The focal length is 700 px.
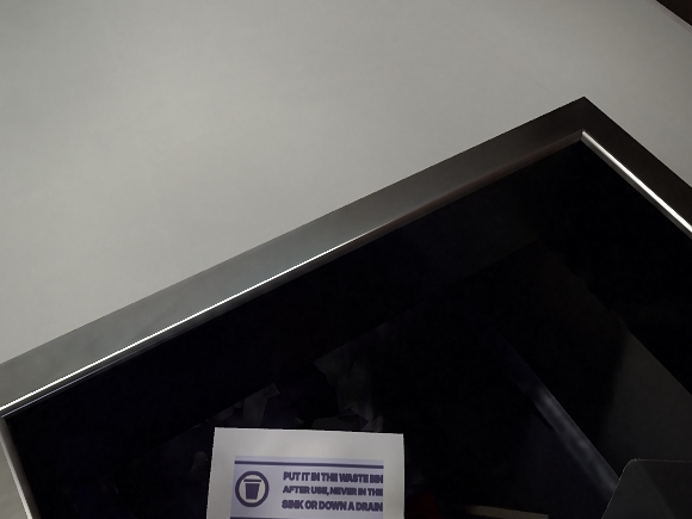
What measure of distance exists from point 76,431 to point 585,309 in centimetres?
36.1

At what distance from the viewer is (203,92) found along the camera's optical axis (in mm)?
316

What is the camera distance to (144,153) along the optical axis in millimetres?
292

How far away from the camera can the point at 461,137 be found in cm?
30.6

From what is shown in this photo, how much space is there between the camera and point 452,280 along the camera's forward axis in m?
0.349

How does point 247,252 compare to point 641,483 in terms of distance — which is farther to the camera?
point 247,252

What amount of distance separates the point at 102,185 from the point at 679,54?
0.280 m

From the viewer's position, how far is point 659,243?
0.300 meters

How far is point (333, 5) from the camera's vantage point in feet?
1.174

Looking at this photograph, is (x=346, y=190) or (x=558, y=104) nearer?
(x=346, y=190)

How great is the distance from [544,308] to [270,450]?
1.370 feet

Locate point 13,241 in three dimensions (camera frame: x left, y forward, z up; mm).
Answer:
(124, 263, 7)

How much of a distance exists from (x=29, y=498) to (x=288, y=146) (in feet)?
0.539

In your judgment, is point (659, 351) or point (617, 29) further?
point (617, 29)

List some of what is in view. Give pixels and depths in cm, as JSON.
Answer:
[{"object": "stirrer", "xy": [508, 516], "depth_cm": 46.6}]

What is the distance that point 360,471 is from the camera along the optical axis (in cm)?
15.9

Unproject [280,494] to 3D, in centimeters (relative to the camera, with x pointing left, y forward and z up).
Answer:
(1.4, 15.5, -5.2)

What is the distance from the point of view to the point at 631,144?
0.306 m
